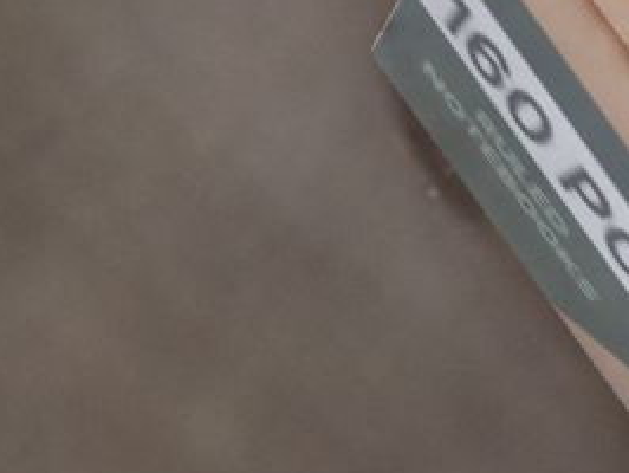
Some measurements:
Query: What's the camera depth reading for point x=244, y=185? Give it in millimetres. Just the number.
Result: 997
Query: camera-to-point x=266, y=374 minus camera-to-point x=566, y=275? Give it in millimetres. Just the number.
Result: 198
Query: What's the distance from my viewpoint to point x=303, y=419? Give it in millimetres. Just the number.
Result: 988
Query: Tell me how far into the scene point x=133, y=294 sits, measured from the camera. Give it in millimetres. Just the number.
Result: 987
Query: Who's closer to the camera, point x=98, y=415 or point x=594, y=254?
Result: point x=594, y=254
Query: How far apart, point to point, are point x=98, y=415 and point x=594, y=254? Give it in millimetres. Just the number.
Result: 363
